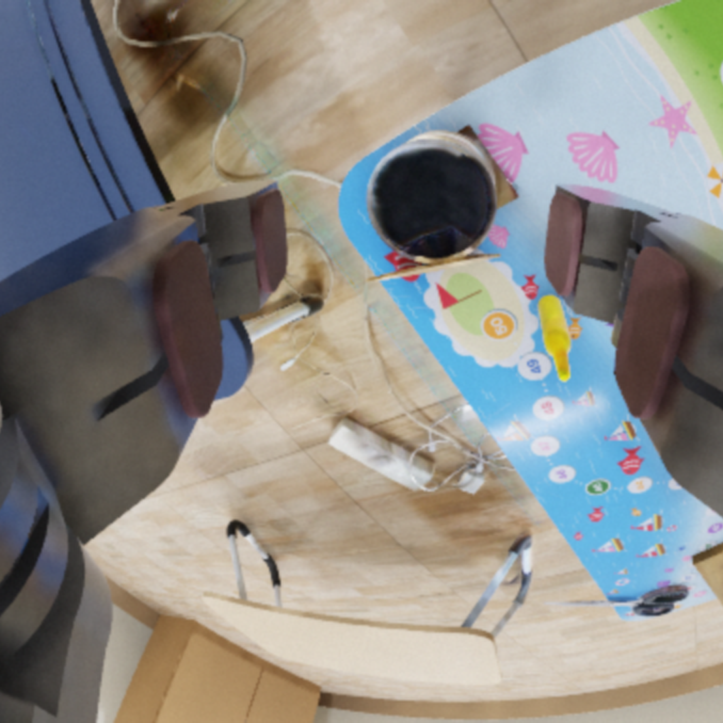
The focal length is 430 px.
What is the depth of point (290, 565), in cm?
111.1
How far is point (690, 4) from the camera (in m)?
0.124
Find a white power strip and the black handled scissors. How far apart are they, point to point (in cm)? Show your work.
White power strip: pixel (349, 435), depth ~ 69.8 cm
Black handled scissors: pixel (654, 599), depth ~ 40.6 cm
Offset in the image plane ~ 42.2 cm
Depth offset = 69.8 - 40.6 = 29.2 cm
Distance = sqrt(offset in the image plane**2 + depth offset**2) = sqrt(42.2**2 + 29.2**2) = 51.3 cm
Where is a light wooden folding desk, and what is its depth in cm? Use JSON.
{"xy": [379, 652], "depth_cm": 72.2}
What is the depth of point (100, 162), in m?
0.235
